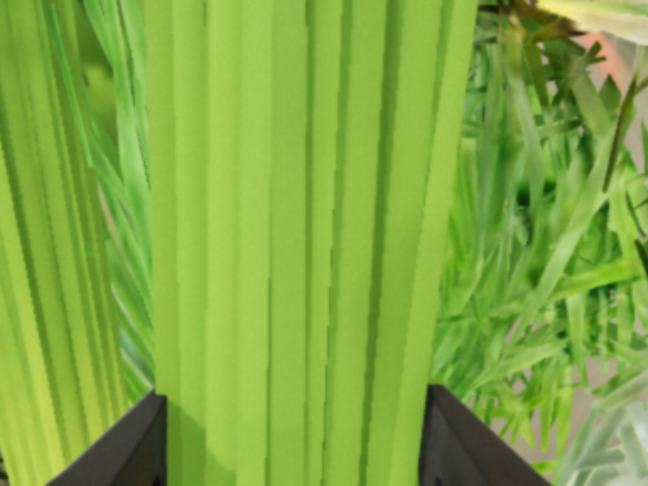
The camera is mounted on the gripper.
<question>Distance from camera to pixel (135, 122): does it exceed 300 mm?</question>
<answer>Nope.</answer>
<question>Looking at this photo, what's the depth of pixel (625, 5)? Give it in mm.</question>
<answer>It's roughly 169 mm from the lens.</answer>
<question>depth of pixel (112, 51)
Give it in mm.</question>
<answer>200 mm from the camera.</answer>
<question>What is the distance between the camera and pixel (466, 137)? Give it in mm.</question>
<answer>Maybe 221 mm.</answer>
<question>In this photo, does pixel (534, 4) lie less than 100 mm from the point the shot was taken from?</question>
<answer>Nope.</answer>
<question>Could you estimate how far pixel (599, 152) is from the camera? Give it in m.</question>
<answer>Roughly 0.236 m from the viewpoint.</answer>
